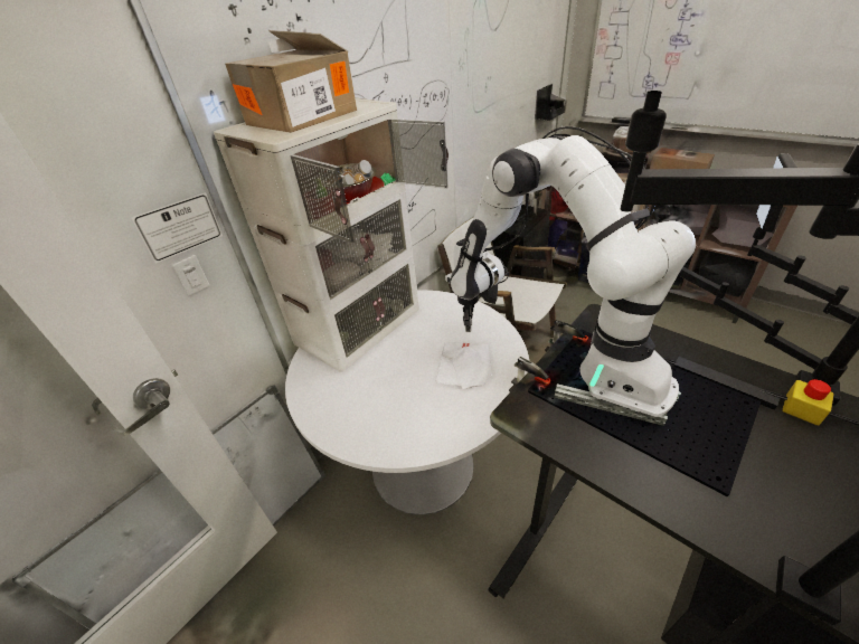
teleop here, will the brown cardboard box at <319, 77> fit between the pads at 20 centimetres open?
no

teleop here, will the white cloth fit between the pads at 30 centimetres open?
yes

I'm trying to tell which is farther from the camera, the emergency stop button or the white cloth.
white cloth

